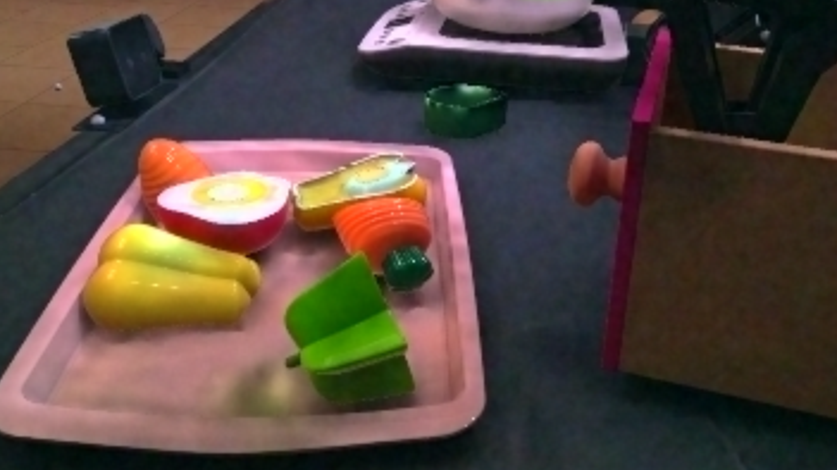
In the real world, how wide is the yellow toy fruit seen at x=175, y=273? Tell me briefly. Roughly 34 millimeters.
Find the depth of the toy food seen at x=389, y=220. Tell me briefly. Close to 319 millimeters.
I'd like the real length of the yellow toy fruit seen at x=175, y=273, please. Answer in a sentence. It measures roughly 59 millimeters.
